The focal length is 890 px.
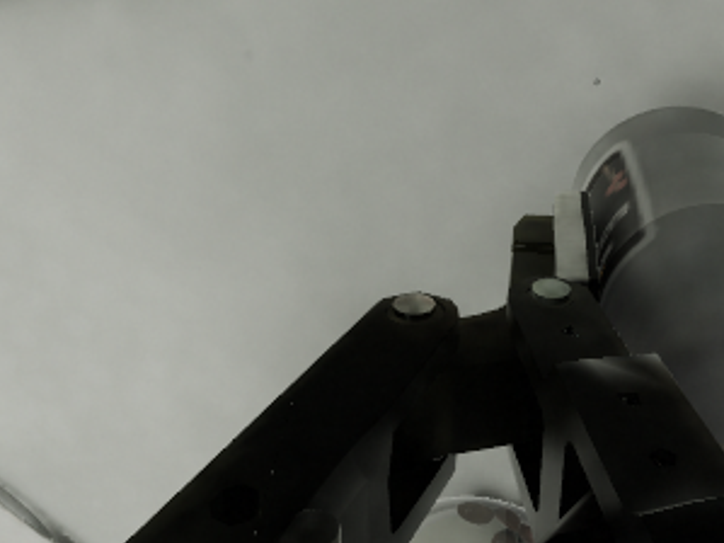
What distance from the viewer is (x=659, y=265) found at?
0.125 metres

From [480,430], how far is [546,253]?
0.118ft

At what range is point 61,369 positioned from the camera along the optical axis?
270 millimetres

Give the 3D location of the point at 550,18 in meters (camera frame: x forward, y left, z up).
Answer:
(0.198, -0.044, 0.059)

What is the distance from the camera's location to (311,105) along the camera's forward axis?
21.9cm

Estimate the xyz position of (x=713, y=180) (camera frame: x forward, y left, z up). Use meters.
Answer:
(0.140, -0.058, 0.015)

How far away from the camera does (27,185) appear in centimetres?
24.4

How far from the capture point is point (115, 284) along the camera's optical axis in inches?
9.98

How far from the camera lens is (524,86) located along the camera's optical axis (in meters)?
0.207

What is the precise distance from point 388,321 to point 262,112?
0.388 ft

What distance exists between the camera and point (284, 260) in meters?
0.241

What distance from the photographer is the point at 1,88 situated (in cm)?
23.3

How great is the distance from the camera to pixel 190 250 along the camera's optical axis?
245mm

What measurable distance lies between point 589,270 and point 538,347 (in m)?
0.025

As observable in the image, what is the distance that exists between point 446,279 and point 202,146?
7.1 centimetres

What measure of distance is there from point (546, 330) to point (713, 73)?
0.380 ft

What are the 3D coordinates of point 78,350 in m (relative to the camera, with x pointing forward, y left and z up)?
(0.266, 0.077, -0.020)
